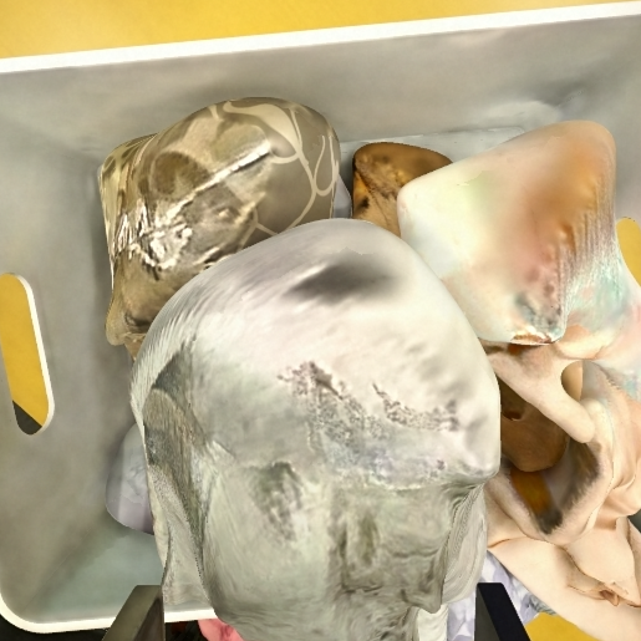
Question: How far should the end effector advance along its axis to be level with pixel x=52, y=118? Measure in inches. No need to be exact.
Answer: About 6 inches along the axis.

Question: Which way should the end effector shift to line up with pixel x=489, y=51, left or right?
Answer: Right, judging by the image.

Question: What translation of the gripper, in its own frame, lands the fingertips on pixel x=616, y=617? Measure in inches. No need to be exact.
Answer: I'd say 6 inches to the right, 4 inches down and 3 inches forward.

Question: What vertical jog, in the end effector's frame, puts the fingertips in line with pixel x=52, y=118? Measure in inches. No need to be exact.
Answer: Roughly 7 inches up.

Question: In the gripper's frame of reference, is pixel x=489, y=51 up or down from the jaws' axis, and how much? Measure in inches. No need to be exact.
Answer: Go 8 inches up.

